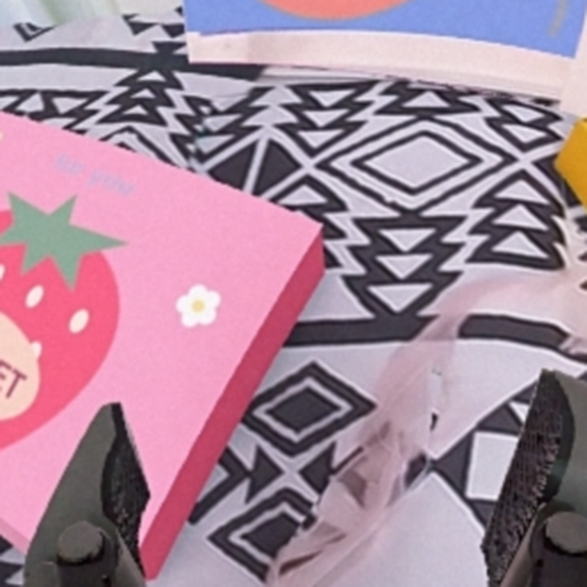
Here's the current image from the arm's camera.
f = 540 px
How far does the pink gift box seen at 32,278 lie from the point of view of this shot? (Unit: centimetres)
32.0 cm
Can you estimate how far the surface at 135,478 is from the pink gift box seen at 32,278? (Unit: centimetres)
25.0 cm
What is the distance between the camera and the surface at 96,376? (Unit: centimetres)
28.8 cm
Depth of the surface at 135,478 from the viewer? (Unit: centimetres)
11.2 cm
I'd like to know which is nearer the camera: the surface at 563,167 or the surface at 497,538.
the surface at 497,538
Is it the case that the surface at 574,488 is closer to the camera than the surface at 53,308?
yes
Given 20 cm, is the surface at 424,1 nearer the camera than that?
no
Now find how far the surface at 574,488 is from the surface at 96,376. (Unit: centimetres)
26.4 cm
